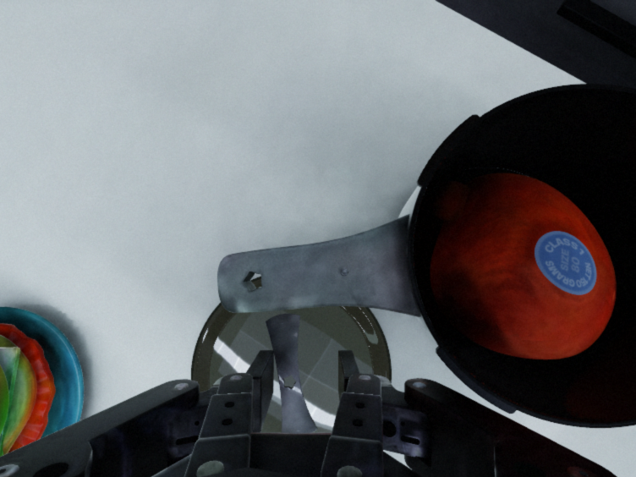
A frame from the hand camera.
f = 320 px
Along the tool axis, pixel 20,171 sits beyond the tool tip by 0.031 m.
Along the tool axis, pixel 258,106 sits beyond the tool tip by 0.038 m.
Along the tool axis, pixel 111,167 sits beyond the tool tip by 0.032 m.
The TCP must translate sideways to align with pixel 20,171, by 0.176 m to the left.
The gripper is lined up with pixel 258,106 once it moves 0.032 m to the left and 0.153 m up.
